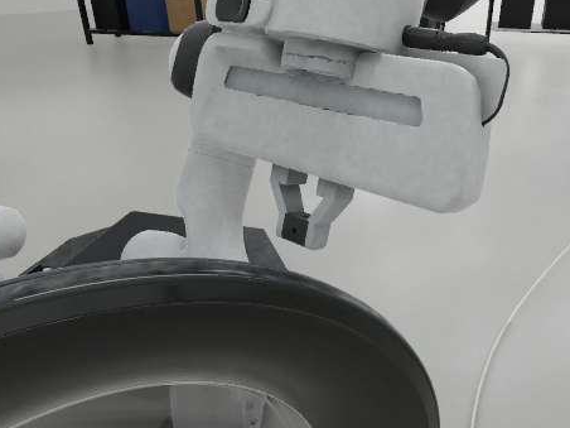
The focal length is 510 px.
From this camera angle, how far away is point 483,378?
1073 millimetres

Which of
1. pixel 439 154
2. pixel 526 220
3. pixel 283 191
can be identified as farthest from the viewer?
pixel 526 220

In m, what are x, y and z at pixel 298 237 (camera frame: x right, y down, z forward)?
(0.009, 0.015, 0.319)

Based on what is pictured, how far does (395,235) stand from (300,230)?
1336 mm

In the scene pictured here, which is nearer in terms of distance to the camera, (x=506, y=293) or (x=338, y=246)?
(x=506, y=293)

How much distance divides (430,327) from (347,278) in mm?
282

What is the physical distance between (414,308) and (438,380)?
23.8cm

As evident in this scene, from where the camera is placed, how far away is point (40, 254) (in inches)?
64.31

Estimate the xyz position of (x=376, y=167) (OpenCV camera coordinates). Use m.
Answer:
(0.049, -0.025, 0.270)

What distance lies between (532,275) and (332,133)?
129.5cm

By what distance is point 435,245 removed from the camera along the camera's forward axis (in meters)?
1.543

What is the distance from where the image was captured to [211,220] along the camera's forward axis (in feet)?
2.562

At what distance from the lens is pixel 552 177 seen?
1.914 meters

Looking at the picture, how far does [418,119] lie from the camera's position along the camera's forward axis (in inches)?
10.09

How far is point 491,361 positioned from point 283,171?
987 mm

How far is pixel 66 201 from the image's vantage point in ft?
6.393

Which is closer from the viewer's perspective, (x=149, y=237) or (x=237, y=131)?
(x=237, y=131)

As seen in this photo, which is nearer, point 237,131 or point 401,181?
point 401,181

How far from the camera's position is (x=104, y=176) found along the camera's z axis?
2.136 m

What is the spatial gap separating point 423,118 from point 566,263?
1.396 metres

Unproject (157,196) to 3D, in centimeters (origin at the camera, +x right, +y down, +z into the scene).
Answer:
(-46.9, -6.7, 194.7)

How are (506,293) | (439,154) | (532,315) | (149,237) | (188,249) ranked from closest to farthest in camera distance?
(439,154)
(188,249)
(149,237)
(532,315)
(506,293)

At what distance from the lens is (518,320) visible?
1.229 m
